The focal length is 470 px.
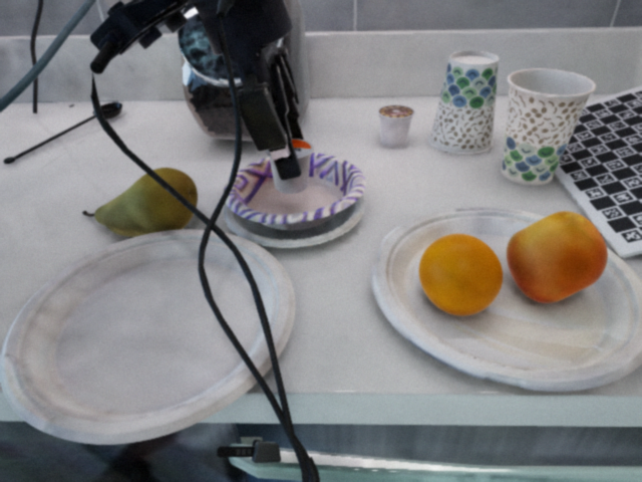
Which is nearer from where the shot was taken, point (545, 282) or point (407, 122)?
point (545, 282)

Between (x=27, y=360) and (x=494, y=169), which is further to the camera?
(x=494, y=169)

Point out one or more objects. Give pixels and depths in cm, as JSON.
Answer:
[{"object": "paper cup", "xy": [543, 143], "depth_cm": 51.3}, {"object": "thin black rod", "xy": [13, 159], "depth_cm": 63.1}, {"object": "orange", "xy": [446, 281], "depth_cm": 36.4}]

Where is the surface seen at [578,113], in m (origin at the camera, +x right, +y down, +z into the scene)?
(0.272, -0.134, 0.497)

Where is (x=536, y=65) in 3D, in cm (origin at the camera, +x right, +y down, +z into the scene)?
(34.7, -28.2, 75.6)

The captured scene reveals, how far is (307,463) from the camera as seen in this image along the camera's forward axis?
30.5 centimetres

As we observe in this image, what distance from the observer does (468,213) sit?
0.478 metres

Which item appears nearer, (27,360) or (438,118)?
(27,360)

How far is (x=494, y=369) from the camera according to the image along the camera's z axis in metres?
0.322

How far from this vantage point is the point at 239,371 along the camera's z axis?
331 mm

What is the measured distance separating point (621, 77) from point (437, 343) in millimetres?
676

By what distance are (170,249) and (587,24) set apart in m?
0.719

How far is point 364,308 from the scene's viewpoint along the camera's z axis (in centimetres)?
39.8

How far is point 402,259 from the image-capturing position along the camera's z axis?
1.432 ft

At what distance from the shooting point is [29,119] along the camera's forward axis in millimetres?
754

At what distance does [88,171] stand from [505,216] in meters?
0.510

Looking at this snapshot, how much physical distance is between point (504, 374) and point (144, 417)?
24.0cm

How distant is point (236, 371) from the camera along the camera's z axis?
33.4 centimetres
